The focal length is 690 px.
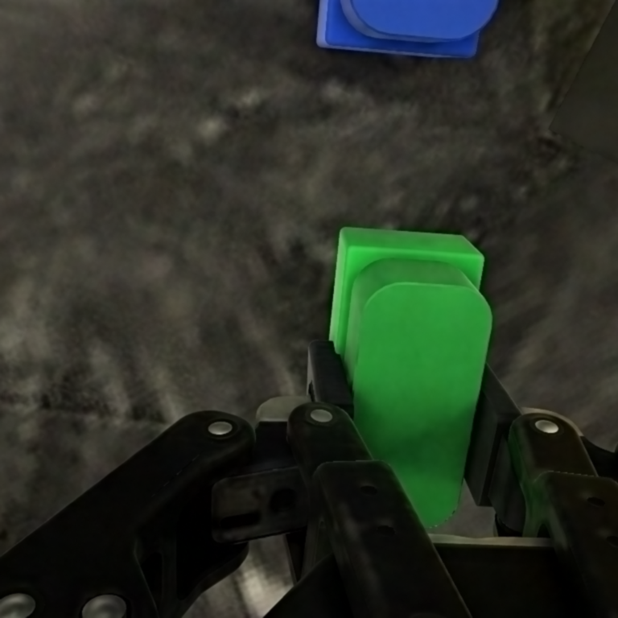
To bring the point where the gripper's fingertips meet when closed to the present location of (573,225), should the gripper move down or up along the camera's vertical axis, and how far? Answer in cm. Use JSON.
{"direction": "up", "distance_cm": 4.1}

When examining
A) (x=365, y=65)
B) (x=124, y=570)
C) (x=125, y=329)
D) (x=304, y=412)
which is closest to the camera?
(x=124, y=570)

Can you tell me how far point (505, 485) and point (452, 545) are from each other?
0.131 ft

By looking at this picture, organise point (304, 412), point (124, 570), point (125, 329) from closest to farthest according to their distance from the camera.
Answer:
point (124, 570)
point (304, 412)
point (125, 329)

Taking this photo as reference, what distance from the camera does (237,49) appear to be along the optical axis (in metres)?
0.176

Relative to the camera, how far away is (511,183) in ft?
0.624

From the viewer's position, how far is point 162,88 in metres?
0.178

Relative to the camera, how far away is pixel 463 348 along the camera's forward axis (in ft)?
0.467

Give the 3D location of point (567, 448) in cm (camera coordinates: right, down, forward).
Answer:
(4.6, 2.5, 12.4)

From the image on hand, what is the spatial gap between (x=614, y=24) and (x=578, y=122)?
0.025m

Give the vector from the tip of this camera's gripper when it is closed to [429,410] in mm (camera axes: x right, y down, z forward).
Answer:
(5, 4, -29)

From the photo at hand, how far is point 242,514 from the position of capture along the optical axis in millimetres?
122

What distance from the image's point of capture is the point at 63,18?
0.563 feet

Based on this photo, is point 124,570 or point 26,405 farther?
point 26,405

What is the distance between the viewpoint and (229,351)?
0.204 m

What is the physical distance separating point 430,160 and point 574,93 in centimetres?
4.1

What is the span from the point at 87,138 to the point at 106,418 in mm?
83

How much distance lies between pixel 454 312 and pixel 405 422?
0.087ft

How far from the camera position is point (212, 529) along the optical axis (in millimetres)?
121

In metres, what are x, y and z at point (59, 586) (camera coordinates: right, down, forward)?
(-0.030, 0.033, 0.082)

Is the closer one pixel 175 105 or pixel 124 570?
pixel 124 570

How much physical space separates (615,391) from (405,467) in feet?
0.316

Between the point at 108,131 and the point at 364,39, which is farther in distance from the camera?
the point at 108,131

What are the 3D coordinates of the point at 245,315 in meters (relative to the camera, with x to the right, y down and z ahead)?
(-0.018, 0.002, 0.200)

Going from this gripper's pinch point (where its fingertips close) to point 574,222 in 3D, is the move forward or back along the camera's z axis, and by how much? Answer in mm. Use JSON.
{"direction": "forward", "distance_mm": 19}

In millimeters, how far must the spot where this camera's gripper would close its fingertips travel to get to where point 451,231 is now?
48

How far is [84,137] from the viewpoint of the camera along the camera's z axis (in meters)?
0.182
